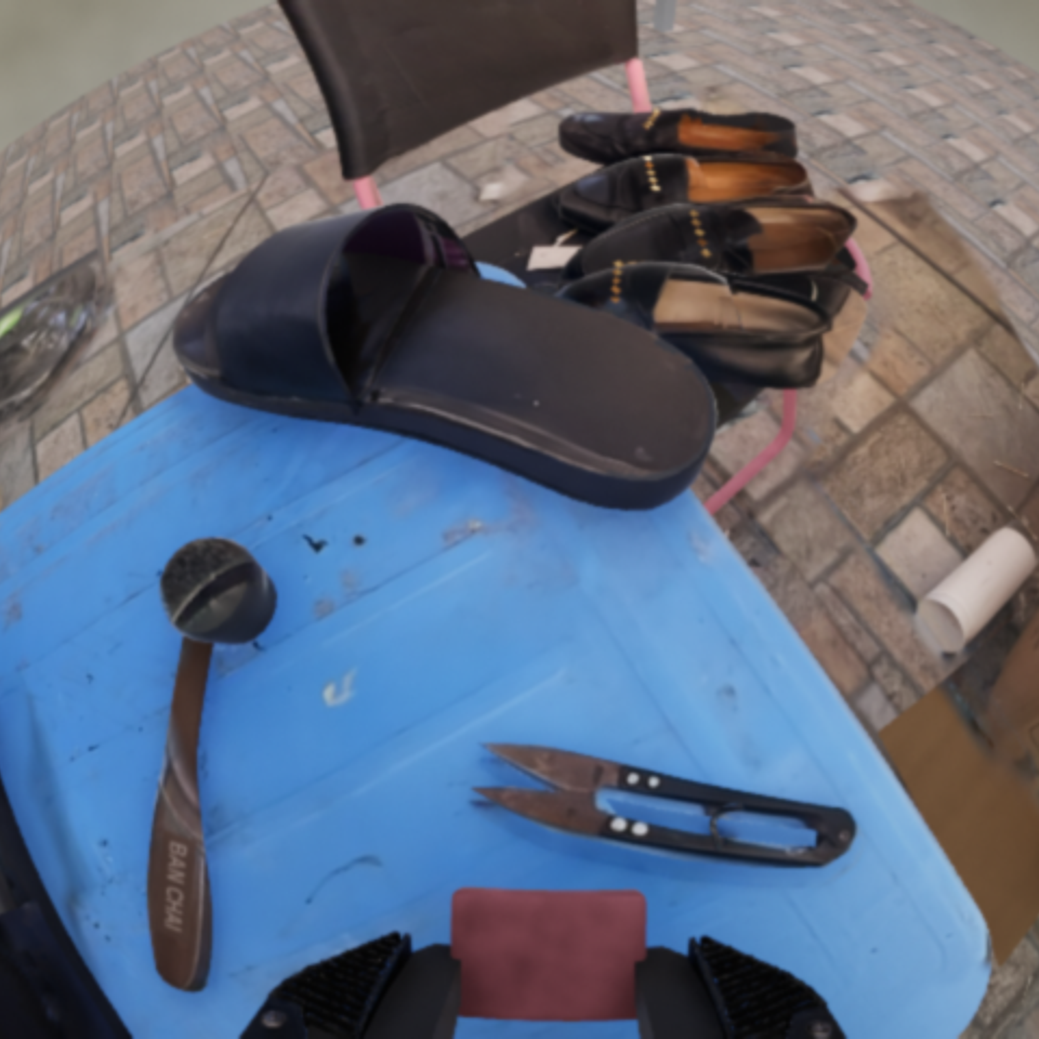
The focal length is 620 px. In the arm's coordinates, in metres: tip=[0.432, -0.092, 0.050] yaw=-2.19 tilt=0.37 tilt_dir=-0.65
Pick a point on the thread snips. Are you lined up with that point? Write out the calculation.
Thread snips: at (585, 797)
Going straight down, the gripper lands at: (550, 926)
Gap right in the image ≈ 0.013 m
Gap up in the image ≈ 0.047 m
Image right, in the arm's axes = (cos(yaw), sin(yaw)) = (cos(-2.19), sin(-2.19)) = (-0.580, -0.814)
Image up, in the arm's axes = (-sin(yaw), cos(yaw)) = (0.814, -0.580)
Move = gap right × image right + gap up × image up = 0.013 × (-0.580, -0.814) + 0.047 × (0.814, -0.580) = (0.031, -0.038) m
New position = tip + move = (0.432, -0.092) + (0.031, -0.038) = (0.463, -0.130) m
Distance to move = √(0.031² + (-0.038)²) = 0.049 m
Lined up (within 0.02 m)? 0.049 ≥ 0.02, so no
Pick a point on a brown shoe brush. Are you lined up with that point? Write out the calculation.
Brown shoe brush: at (211, 576)
Going straight down, the gripper lands at: (550, 926)
Gap right in the image ≈ -0.127 m
Gap up in the image ≈ 0.117 m
Image right, in the arm's axes = (cos(yaw), sin(yaw)) = (cos(-2.19), sin(-2.19)) = (-0.580, -0.814)
Image up, in the arm's axes = (-sin(yaw), cos(yaw)) = (0.814, -0.580)
Move = gap right × image right + gap up × image up = -0.127 × (-0.580, -0.814) + 0.117 × (0.814, -0.580) = (0.169, 0.036) m
New position = tip + move = (0.432, -0.092) + (0.169, 0.036) = (0.601, -0.056) m
Distance to move = √(0.169² + 0.036²) = 0.173 m
Lined up (within 0.02 m)? 0.173 ≥ 0.02, so no
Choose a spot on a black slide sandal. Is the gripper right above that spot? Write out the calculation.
Black slide sandal: at (308, 340)
Going straight down, the gripper lands at: (550, 926)
Gap right in the image ≈ -0.097 m
Gap up in the image ≈ 0.208 m
Image right, in the arm's axes = (cos(yaw), sin(yaw)) = (cos(-2.19), sin(-2.19)) = (-0.580, -0.814)
Image up, in the arm's axes = (-sin(yaw), cos(yaw)) = (0.814, -0.580)
Move = gap right × image right + gap up × image up = -0.097 × (-0.580, -0.814) + 0.208 × (0.814, -0.580) = (0.226, -0.042) m
New position = tip + move = (0.432, -0.092) + (0.226, -0.042) = (0.658, -0.134) m
Distance to move = √(0.226² + (-0.042)²) = 0.230 m
Lined up (within 0.02 m)? 0.230 ≥ 0.02, so no
